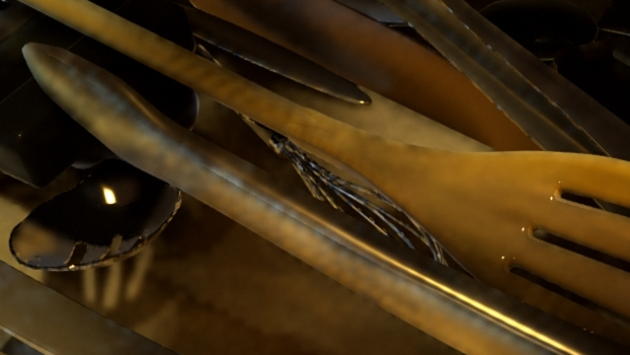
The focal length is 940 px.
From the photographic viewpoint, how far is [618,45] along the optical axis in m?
0.317

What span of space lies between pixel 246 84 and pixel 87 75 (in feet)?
0.160

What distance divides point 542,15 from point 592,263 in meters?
0.128

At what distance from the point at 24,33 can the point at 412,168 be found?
0.524ft

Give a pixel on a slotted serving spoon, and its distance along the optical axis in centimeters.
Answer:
(130, 212), 32.0 centimeters

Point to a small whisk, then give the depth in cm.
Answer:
(286, 146), 32.4 cm

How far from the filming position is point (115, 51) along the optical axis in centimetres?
32.2

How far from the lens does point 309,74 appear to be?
352 mm

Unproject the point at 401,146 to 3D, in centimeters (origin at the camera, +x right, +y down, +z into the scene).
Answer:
(2.5, -0.9, 26.8)

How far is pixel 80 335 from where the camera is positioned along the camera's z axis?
0.246 meters

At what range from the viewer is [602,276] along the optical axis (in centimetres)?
23.4

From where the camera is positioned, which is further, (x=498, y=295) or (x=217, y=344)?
(x=217, y=344)

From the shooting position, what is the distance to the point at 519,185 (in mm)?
251

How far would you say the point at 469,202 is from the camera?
0.255 metres

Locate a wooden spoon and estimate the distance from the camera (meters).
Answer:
[452, 191], 0.258 meters

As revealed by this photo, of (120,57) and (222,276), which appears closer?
(222,276)

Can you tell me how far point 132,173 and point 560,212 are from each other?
0.152 m

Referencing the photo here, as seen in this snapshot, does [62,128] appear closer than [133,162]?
No

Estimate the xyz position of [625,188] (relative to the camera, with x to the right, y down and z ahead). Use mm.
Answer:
(79, 3, 238)

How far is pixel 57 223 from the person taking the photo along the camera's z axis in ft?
1.012
